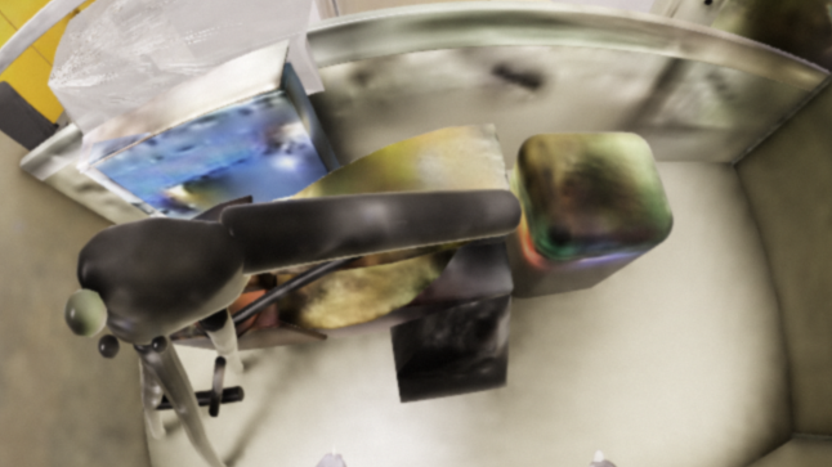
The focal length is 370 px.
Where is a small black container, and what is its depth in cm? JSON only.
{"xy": [438, 357], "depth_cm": 16.2}
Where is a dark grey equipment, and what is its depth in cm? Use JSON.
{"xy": [142, 309], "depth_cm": 5.7}
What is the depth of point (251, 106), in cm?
14.5
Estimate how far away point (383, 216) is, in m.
0.094
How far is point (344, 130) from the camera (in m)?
0.224
